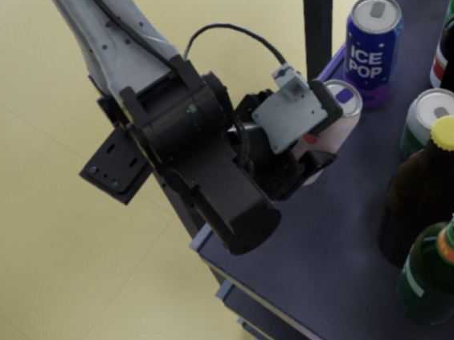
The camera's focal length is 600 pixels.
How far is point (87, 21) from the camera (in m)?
0.47
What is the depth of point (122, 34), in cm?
47.6
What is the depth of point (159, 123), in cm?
48.5
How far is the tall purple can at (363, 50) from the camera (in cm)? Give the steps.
Actual size ≈ 6.3 cm
Edge pixels: (345, 49), (398, 52)
Apparent size = √((398 − 345)² + (52 − 49)²) = 53 px
Distance from the camera = focal length × actual size / apparent size = 600 × 6.3 / 53 = 71.3 cm
